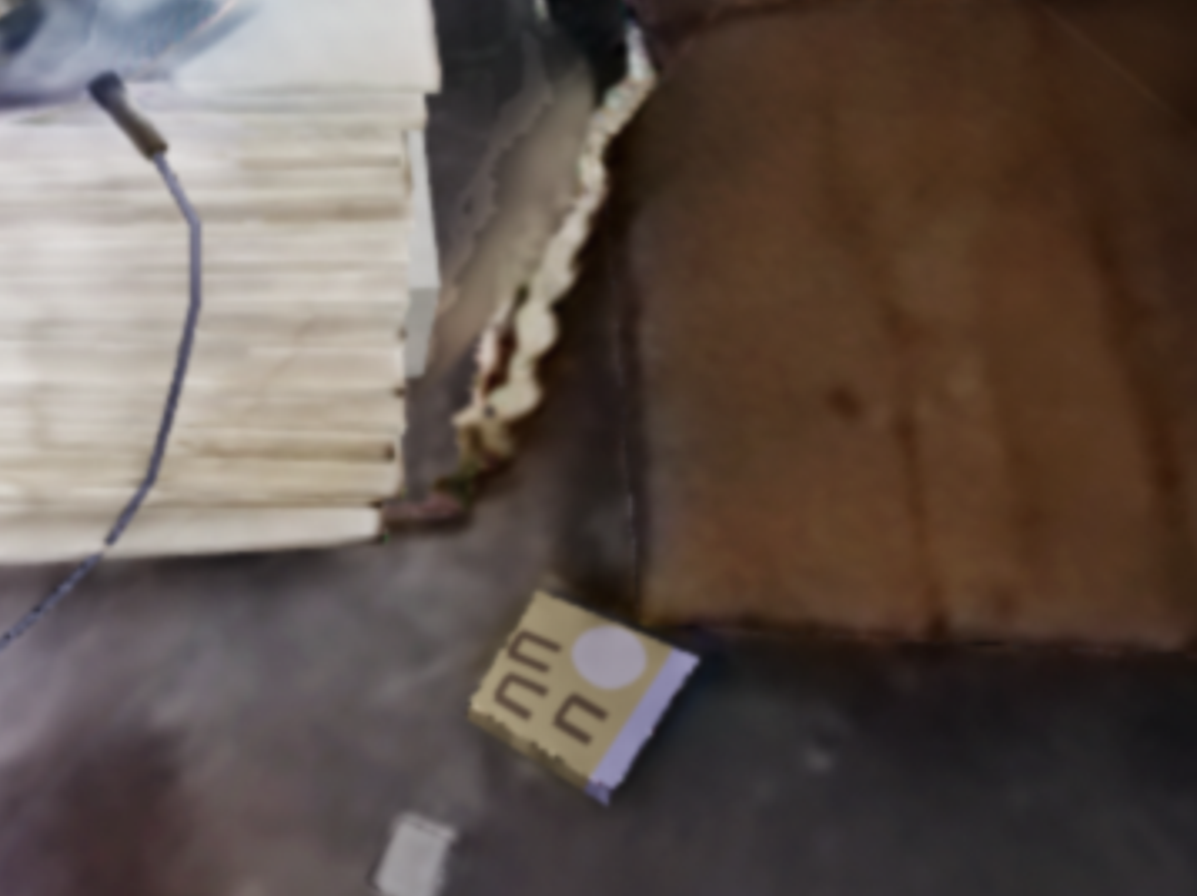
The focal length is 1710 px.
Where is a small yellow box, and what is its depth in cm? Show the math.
Position in the image: (563, 710)
Edges: (506, 642), (652, 731)
Apparent size = √((652 - 506)² + (731 - 642)²) = 171 px
True size ≈ 9.7 cm
Distance from the camera = focal length × true size / apparent size = 1710 × 9.7 / 171 = 97.0 cm
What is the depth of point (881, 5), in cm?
142.9
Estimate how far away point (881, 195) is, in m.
1.289
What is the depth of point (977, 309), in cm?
122.6
